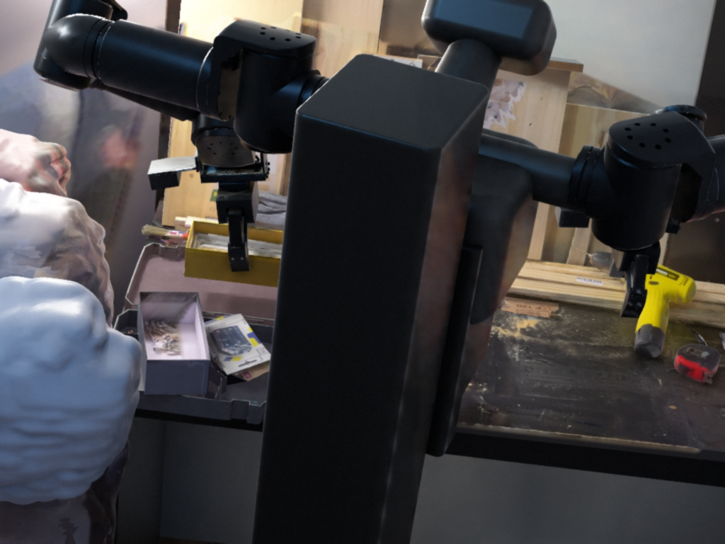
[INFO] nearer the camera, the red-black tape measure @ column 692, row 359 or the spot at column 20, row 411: the spot at column 20, row 411
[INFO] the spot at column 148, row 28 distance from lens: 1.87 metres
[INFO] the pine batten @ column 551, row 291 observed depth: 2.47 metres
